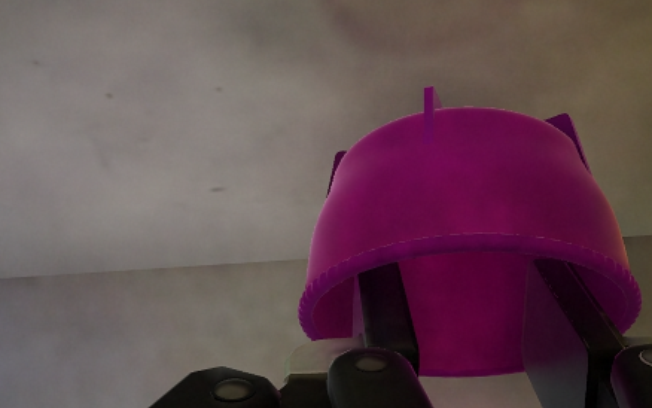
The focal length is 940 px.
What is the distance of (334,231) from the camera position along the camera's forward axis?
155 mm

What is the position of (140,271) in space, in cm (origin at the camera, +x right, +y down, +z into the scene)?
(-5.1, 1.9, 26.1)

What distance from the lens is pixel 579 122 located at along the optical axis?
0.686 feet

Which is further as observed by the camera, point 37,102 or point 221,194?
point 221,194

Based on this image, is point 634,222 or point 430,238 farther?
point 634,222

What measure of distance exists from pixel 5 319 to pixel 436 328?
12.5 cm

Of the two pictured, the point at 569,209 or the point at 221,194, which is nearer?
the point at 569,209

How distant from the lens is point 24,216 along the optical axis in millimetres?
233

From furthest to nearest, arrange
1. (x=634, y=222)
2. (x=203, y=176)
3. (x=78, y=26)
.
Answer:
(x=634, y=222)
(x=203, y=176)
(x=78, y=26)

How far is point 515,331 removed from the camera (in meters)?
0.190

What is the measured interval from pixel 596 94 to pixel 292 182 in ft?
0.241

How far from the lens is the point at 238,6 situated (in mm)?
170

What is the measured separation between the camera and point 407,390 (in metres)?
0.119

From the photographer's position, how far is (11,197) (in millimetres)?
224

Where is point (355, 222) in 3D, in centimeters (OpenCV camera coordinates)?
(0.5, 0.3, 15.1)

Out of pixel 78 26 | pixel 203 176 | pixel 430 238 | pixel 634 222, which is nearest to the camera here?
pixel 430 238

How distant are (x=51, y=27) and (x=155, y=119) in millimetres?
34

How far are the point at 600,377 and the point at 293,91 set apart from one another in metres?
0.089

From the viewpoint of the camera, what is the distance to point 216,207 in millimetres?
234

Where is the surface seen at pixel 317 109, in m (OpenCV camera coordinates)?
(-0.002, -0.020, 0.199)

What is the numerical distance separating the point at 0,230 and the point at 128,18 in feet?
0.295

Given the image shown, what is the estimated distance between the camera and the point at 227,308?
25.5 cm
